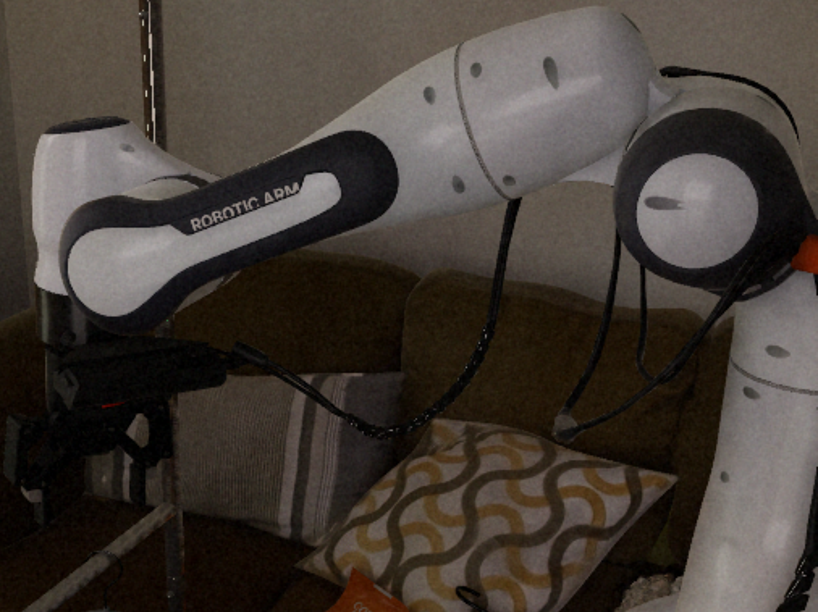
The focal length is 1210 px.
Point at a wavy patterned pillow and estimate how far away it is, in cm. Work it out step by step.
Location: (558, 506)
Opposite edges: (406, 457), (577, 592)
Apparent size = √((577 - 406)² + (592 - 457)²) = 218 px
True size ≈ 36.9 cm
Depth = focal length × true size / apparent size = 1210 × 36.9 / 218 = 204.8 cm
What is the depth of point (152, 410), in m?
1.073
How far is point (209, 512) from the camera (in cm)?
224.8
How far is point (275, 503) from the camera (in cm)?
217.8
